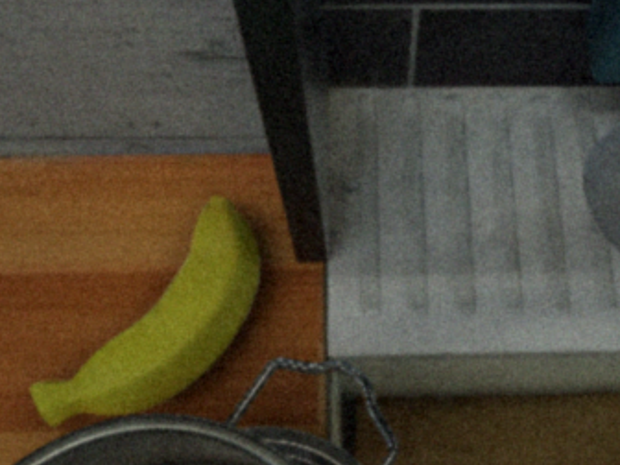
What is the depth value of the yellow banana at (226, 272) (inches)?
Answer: 10.0 inches
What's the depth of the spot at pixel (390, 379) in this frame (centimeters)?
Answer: 32.0 centimeters
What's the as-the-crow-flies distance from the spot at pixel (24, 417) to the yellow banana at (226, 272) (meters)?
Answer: 0.091 meters
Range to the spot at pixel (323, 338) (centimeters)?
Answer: 27.1 centimeters
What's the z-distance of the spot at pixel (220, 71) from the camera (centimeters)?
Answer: 25.5 centimeters
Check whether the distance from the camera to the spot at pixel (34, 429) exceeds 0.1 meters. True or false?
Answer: true
